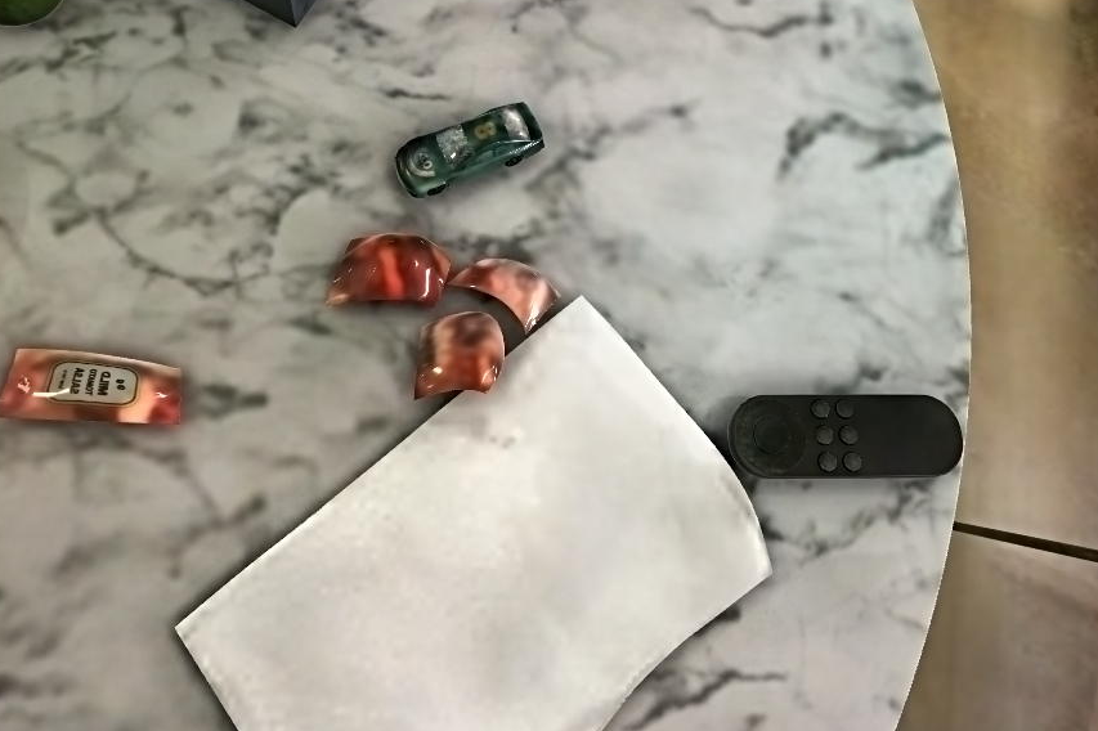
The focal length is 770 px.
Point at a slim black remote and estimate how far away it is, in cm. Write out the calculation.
Position in the image: (784, 420)
Edges: (728, 436), (962, 436)
Size in pixels = 962 - 728 = 234 px
Actual size: about 11.2 cm
Distance = focal length * actual size / size in pixels = 770 * 11.2 / 234 = 36.9 cm
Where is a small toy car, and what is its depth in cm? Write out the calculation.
Position in the image: (507, 139)
Edges: (397, 177), (537, 123)
Size in pixels = sqrt((537 - 397)^2 + (177 - 123)^2) = 150 px
Actual size: about 7.2 cm
Distance = focal length * actual size / size in pixels = 770 * 7.2 / 150 = 37.0 cm
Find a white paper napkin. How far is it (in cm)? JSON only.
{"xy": [407, 680], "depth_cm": 31.2}
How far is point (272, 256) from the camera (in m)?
0.352
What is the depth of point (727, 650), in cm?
33.6
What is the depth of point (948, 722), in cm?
108.7
